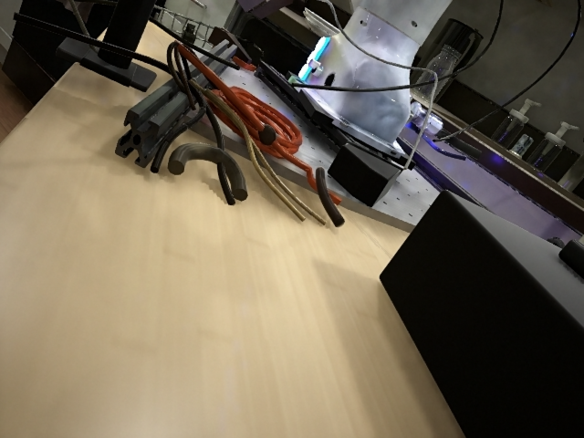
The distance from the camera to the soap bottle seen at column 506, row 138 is 164.6cm.
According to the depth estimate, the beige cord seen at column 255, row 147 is 47.0cm from the camera.
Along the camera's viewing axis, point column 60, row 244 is 24.8cm out.
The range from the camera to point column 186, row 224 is 32.8cm.
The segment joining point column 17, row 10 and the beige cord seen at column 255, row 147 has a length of 236.1cm.
